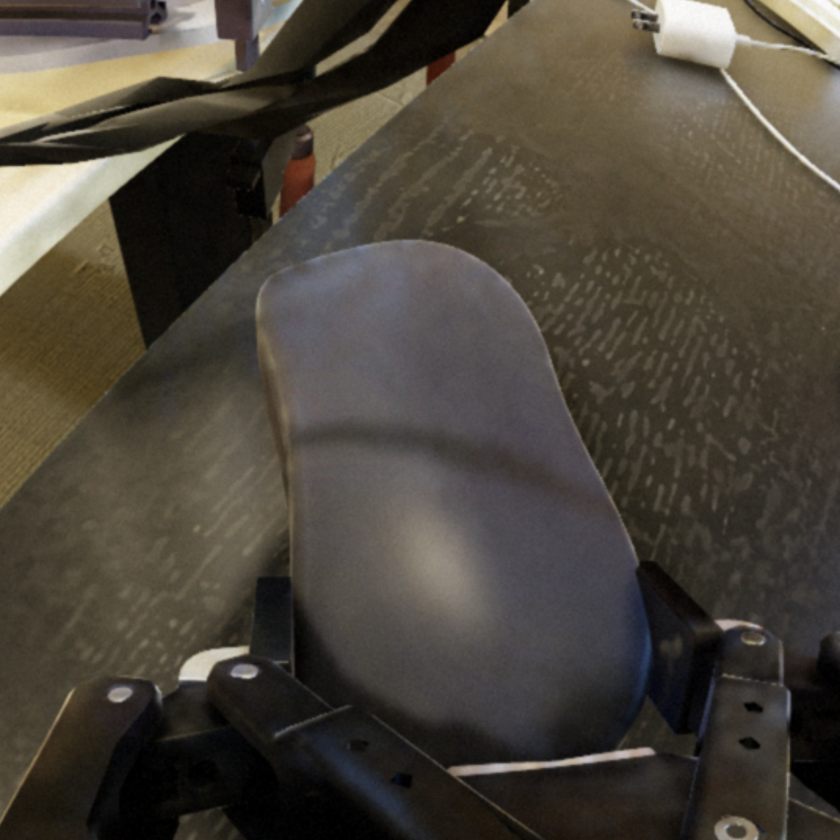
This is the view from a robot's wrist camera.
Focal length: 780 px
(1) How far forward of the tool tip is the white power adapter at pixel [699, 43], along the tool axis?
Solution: That'd be 0.248 metres.
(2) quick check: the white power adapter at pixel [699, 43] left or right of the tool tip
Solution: Hmm, right.
